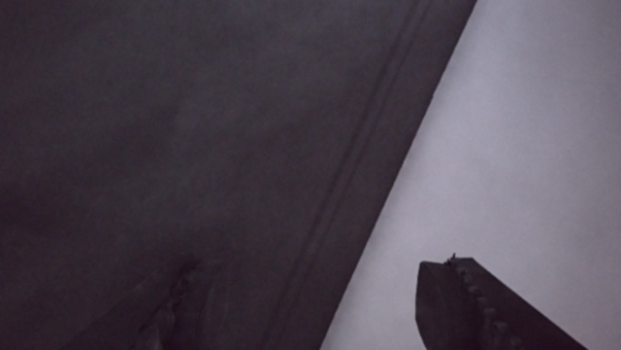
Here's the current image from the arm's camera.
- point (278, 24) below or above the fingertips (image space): above
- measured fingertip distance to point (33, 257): 8.0 cm
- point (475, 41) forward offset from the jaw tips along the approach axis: 9.8 cm
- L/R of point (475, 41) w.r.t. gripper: right
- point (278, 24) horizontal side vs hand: left
